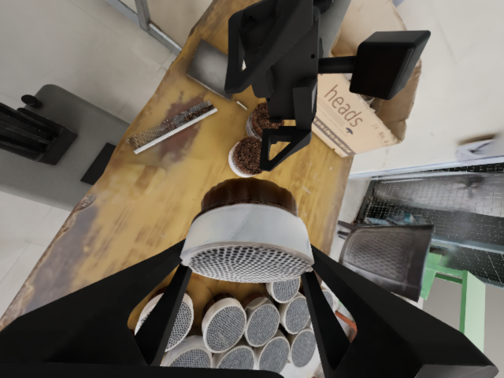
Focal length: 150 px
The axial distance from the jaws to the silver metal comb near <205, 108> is 0.280 metres.
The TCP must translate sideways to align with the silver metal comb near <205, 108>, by 0.102 metres to the left.
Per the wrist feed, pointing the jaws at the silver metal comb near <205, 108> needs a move up.
